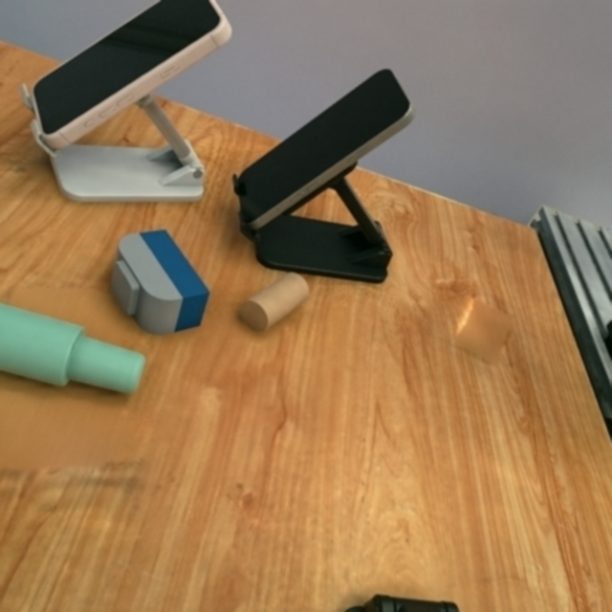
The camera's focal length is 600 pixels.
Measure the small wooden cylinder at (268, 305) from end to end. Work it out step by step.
Real size: about 5.4 cm
Opposite edges: (244, 322), (305, 281)
Size in the image = sqrt((305 - 244)^2 + (322 - 281)^2) = 73 px
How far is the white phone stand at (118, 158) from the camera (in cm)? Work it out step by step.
Real size: about 10.6 cm
Opposite edges: (55, 173), (190, 143)
Size in the image = sqrt((190 - 55)^2 + (173 - 143)^2) = 138 px
Distance from the camera = focal length * real size / size in the image = 600 * 10.6 / 138 = 46.1 cm
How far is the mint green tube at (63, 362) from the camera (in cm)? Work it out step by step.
Real size: about 3.3 cm
Opposite edges: (57, 385), (75, 324)
Size in the image = sqrt((75 - 57)^2 + (385 - 324)^2) = 64 px
Distance from the camera = focal length * real size / size in the image = 600 * 3.3 / 64 = 30.9 cm
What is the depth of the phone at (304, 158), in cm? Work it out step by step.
Real size: about 14.5 cm
Opposite edges: (239, 204), (404, 90)
Size in the image = sqrt((404 - 239)^2 + (204 - 90)^2) = 201 px
Distance from the camera = focal length * real size / size in the image = 600 * 14.5 / 201 = 43.3 cm
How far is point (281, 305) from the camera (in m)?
0.41
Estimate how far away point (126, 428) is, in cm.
32.4
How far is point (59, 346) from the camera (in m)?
0.31
